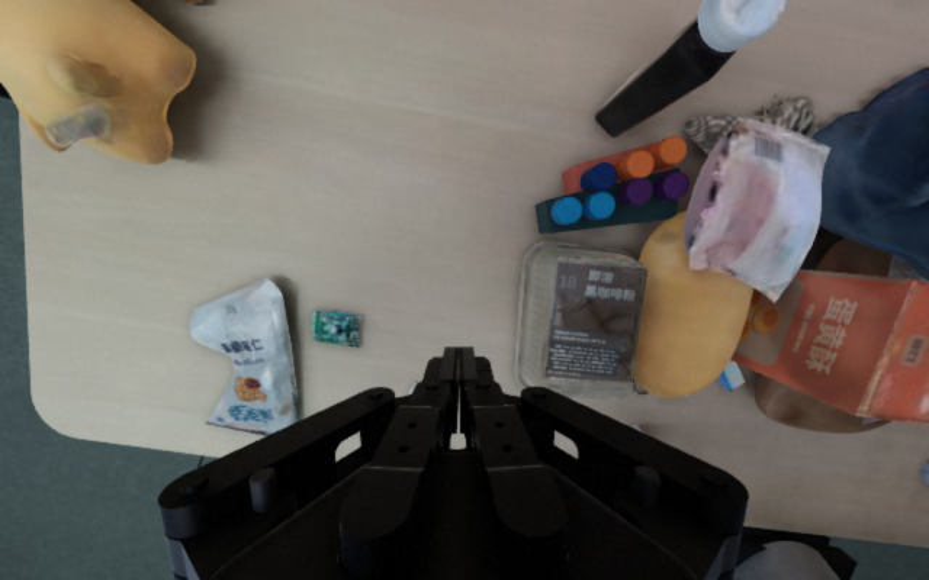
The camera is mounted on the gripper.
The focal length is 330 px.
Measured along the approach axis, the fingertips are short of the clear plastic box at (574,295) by 17.1 centimetres.
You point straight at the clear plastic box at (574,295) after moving 11.0 centimetres right and 0.0 centimetres up.
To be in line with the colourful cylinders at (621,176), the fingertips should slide 15.3 centimetres right.
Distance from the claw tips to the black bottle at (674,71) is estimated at 25.4 centimetres.
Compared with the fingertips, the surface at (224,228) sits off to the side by 25.6 centimetres left.
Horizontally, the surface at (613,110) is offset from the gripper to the right.
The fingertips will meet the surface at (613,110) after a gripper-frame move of 14.4 centimetres right, 17.2 centimetres up and 19.5 centimetres forward.
